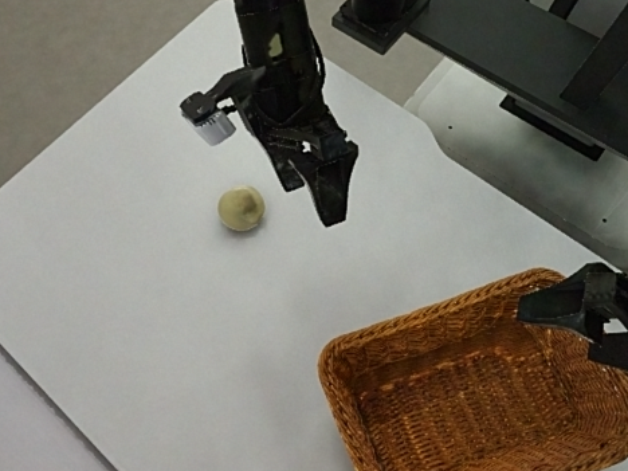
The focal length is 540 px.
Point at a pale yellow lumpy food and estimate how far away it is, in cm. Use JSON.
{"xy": [250, 207], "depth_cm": 69.1}
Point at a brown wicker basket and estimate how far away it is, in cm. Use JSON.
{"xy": [479, 379], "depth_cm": 60.4}
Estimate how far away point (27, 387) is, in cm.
64.2
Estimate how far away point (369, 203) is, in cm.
71.9
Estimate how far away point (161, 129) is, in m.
0.778
